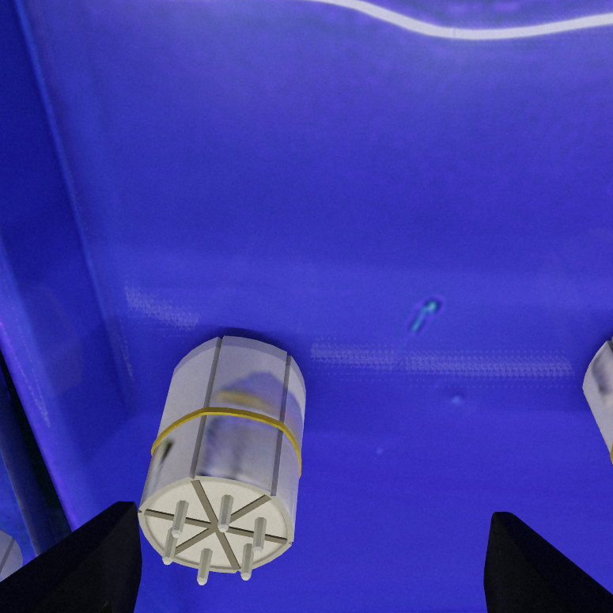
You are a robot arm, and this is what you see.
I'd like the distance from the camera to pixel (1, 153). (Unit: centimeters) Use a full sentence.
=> Pixel (1, 153) sits 16.4 centimeters from the camera.
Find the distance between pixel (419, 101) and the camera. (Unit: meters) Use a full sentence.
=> The distance from the camera to pixel (419, 101) is 0.167 meters.
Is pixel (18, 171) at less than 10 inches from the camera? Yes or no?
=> yes
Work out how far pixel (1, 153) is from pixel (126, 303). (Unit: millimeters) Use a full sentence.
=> The vector from pixel (1, 153) to pixel (126, 303) has a length of 61 millimeters.
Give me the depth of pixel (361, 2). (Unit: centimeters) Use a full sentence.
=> The distance from the camera to pixel (361, 2) is 15.6 centimeters.
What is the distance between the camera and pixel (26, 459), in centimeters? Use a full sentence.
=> Pixel (26, 459) lies at roughly 21.8 centimeters from the camera.
